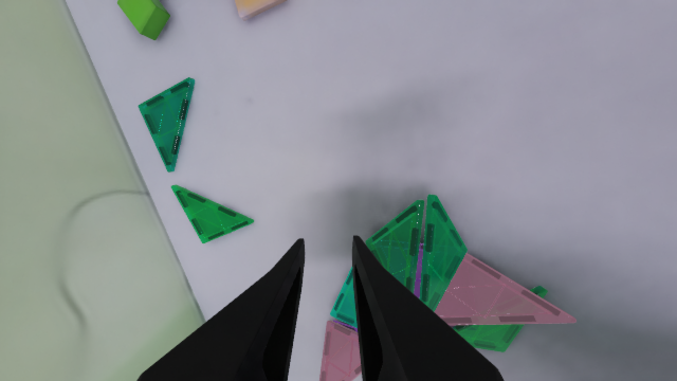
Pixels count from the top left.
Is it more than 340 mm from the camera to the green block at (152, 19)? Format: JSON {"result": false}
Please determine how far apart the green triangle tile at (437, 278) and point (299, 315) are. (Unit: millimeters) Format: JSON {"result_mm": 160}
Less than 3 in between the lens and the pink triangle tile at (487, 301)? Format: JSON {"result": false}
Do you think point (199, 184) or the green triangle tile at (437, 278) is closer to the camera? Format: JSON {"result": "green triangle tile at (437, 278)"}
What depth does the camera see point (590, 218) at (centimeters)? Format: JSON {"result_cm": 14.9}
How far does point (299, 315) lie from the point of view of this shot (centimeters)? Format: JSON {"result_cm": 22.6}
